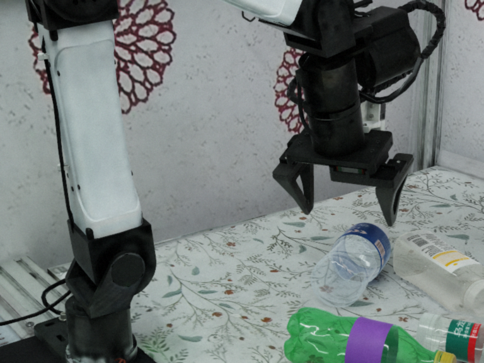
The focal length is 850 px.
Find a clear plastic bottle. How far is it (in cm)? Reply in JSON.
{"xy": [346, 278], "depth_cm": 94.9}
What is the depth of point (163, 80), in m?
1.181
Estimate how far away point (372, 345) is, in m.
0.792
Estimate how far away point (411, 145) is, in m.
1.500
